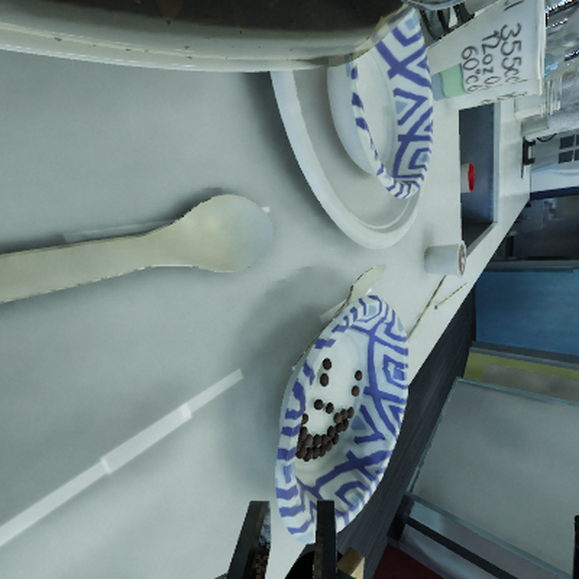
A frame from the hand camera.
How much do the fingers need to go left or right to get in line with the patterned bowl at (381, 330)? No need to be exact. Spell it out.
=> Six centimetres right.
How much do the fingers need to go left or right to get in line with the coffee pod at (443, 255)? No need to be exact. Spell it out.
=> Sixteen centimetres right.
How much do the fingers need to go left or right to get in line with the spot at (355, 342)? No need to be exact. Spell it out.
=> Four centimetres right.
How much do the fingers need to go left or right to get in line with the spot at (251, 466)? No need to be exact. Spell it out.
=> Three centimetres left.
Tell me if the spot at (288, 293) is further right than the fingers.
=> No.
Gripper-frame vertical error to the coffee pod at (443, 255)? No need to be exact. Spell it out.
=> Ten centimetres up.
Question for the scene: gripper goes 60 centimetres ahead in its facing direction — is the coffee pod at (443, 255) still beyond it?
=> No.
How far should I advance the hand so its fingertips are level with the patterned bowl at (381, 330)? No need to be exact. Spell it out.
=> Twelve centimetres.
